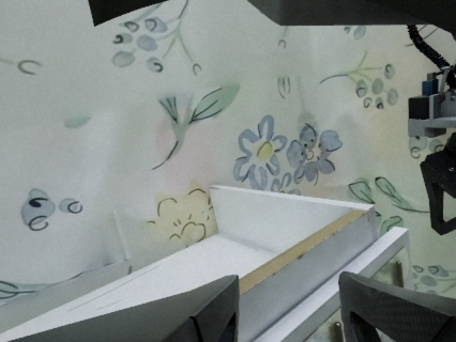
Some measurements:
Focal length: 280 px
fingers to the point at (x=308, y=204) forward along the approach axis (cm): 15.4
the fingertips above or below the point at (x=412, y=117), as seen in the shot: below
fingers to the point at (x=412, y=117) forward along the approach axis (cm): 24.0
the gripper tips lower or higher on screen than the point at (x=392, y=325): higher
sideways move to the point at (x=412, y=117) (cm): right: 16.4
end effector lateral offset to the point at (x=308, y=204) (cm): right: 3.2
